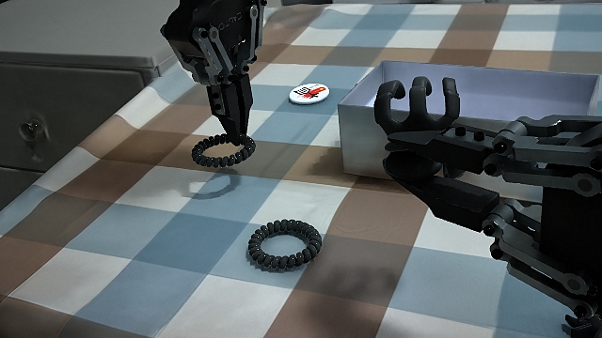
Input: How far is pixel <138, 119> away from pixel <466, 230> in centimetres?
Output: 38.0
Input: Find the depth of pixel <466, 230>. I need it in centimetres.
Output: 45.8
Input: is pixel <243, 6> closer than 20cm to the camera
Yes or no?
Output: no
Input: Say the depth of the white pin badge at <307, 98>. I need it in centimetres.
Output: 68.1
